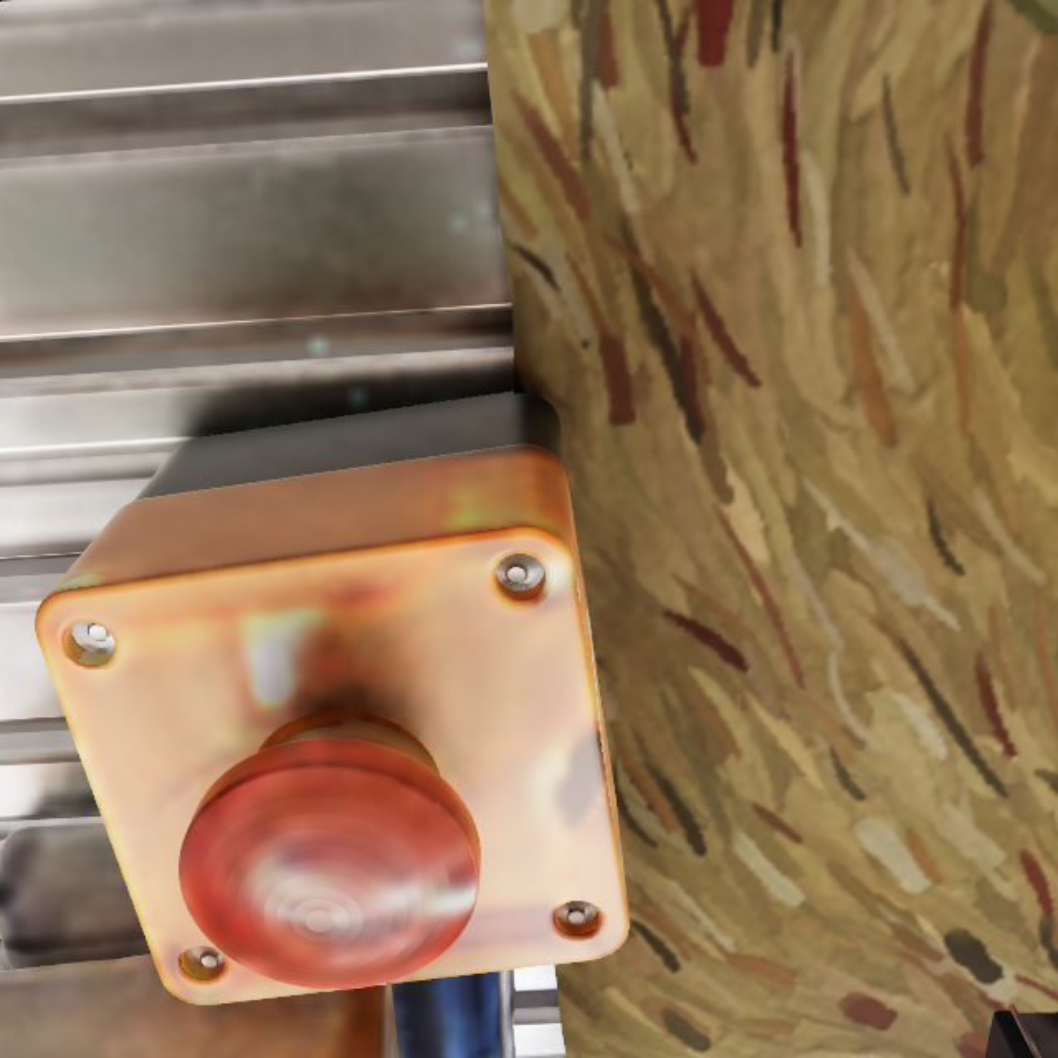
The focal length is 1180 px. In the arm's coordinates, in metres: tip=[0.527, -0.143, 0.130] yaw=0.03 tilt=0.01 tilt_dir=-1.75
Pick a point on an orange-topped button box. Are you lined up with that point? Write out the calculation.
Orange-topped button box: at (270, 685)
Spot straight below the gripper: (485, 718)
Offset right in the image ~ -0.030 m
Offset up in the image ~ 0.006 m
Image right, in the arm's axes = (cos(yaw), sin(yaw)) = (cos(0.03), sin(0.03)) = (1.000, 0.030)
Image up, in the arm's axes = (-sin(yaw), cos(yaw)) = (-0.030, 1.000)
Move = offset right * image right + offset up * image up = -0.030 * (1.000, 0.030) + 0.006 * (-0.030, 1.000) = (-0.030, 0.005) m
Target = tip + move = (0.527, -0.143) + (-0.030, 0.005) = (0.497, -0.138) m
Length of the move = sqrt((-0.030)**2 + 0.005**2) = 0.030 m
Lined up (within 0.02 m)? 0.030 >= 0.02, so no
